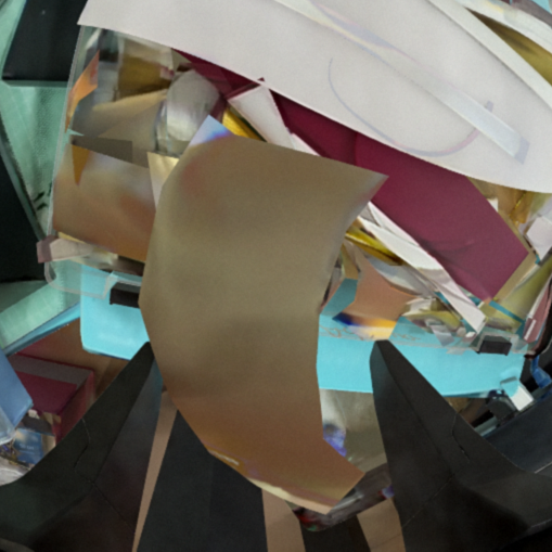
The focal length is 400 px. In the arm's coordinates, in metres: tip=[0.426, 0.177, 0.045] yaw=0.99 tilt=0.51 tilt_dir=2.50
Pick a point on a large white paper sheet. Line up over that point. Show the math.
Large white paper sheet: at (279, 34)
Where the gripper would land: (251, 291)
Error right in the picture ≈ 0.014 m
Error up in the picture ≈ 0.132 m
Picture right, in the arm's axes = (cos(yaw), sin(yaw)) = (cos(0.99), sin(0.99)) = (0.549, 0.836)
Picture up, in the arm's axes = (-sin(yaw), cos(yaw)) = (-0.836, 0.549)
Move = error right × picture right + error up × picture up = 0.014 × (0.549, 0.836) + 0.132 × (-0.836, 0.549) = (-0.103, 0.084) m
Target = tip + move = (0.426, 0.177) + (-0.103, 0.084) = (0.323, 0.261) m
Length of the move = √((-0.103)² + 0.084²) = 0.133 m
Lined up before moving (within 0.02 m)? 0.133 ≥ 0.02, so no
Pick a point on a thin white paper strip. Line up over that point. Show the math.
Thin white paper strip: at (436, 89)
Where the gripper would land: (251, 291)
Error right in the picture ≈ 0.099 m
Error up in the picture ≈ 0.110 m
Picture right, in the arm's axes = (cos(yaw), sin(yaw)) = (cos(0.99), sin(0.99)) = (0.549, 0.836)
Picture up, in the arm's axes = (-sin(yaw), cos(yaw)) = (-0.836, 0.549)
Move = error right × picture right + error up × picture up = 0.099 × (0.549, 0.836) + 0.110 × (-0.836, 0.549) = (-0.038, 0.143) m
Target = tip + move = (0.426, 0.177) + (-0.038, 0.143) = (0.388, 0.320) m
Length of the move = √((-0.038)² + 0.143²) = 0.148 m
Lined up before moving (within 0.02 m)? 0.148 ≥ 0.02, so no
